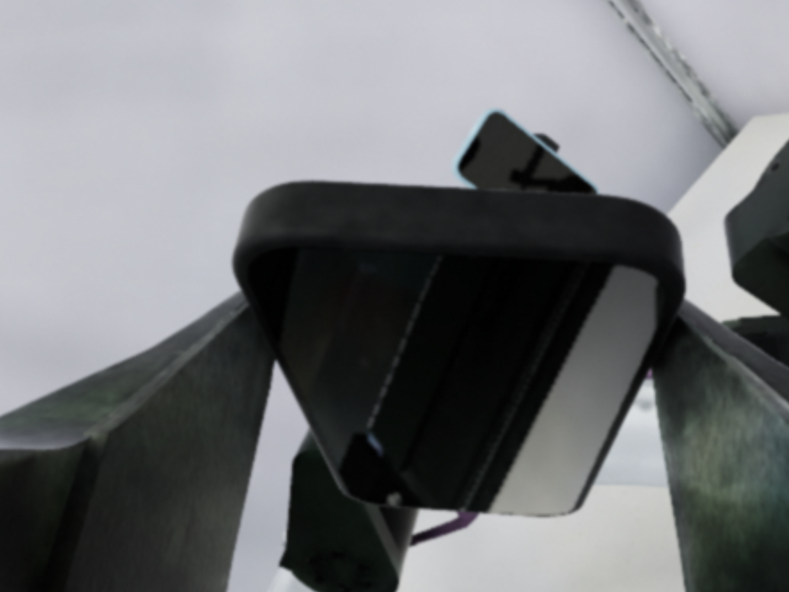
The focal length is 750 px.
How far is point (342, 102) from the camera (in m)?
0.857
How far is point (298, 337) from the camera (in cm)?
14.3
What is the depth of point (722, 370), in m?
0.112
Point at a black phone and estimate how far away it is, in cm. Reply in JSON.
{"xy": [449, 409], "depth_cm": 16.8}
